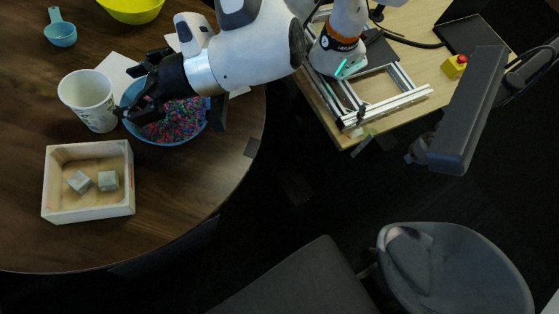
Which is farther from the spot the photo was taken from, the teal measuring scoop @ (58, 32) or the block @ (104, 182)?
The teal measuring scoop

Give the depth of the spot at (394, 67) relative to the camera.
119.8 centimeters

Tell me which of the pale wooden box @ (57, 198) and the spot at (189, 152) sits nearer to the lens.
The pale wooden box @ (57, 198)

